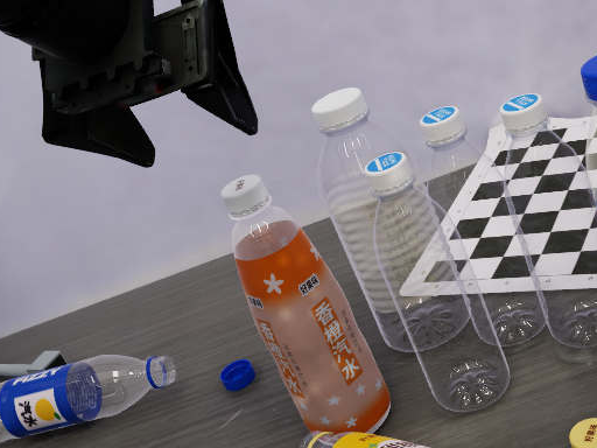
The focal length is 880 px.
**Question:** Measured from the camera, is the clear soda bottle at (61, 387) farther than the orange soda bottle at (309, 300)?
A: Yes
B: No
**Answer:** A

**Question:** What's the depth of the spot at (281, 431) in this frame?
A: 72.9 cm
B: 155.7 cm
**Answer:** A

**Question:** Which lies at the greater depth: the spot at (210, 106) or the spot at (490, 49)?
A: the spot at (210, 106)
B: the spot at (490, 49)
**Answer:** B

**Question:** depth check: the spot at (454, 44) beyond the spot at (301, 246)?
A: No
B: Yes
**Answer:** B

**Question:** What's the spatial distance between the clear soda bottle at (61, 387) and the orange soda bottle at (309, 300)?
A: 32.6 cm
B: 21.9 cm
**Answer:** A

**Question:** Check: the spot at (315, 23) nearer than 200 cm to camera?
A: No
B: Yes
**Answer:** B

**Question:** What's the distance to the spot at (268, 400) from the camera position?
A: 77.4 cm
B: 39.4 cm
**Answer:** A

